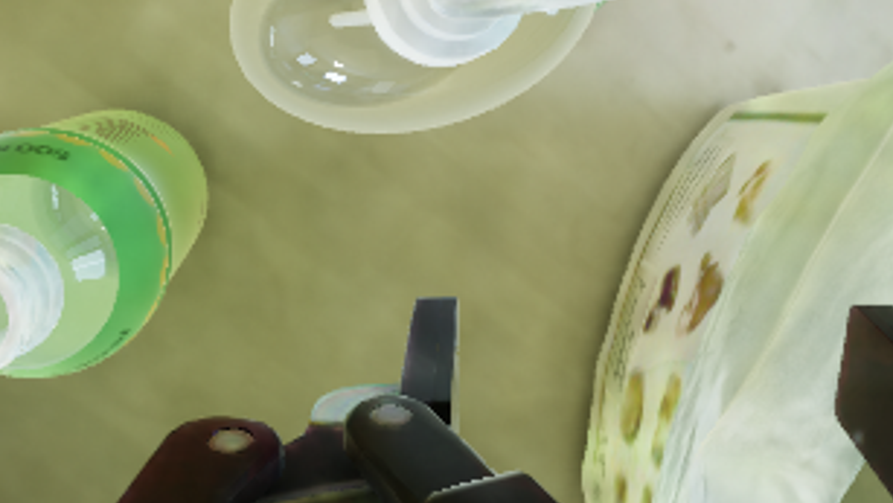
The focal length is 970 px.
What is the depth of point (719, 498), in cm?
24.7
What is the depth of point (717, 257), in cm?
34.1
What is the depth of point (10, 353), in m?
0.199
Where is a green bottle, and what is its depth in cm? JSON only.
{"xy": [24, 286], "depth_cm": 20.2}
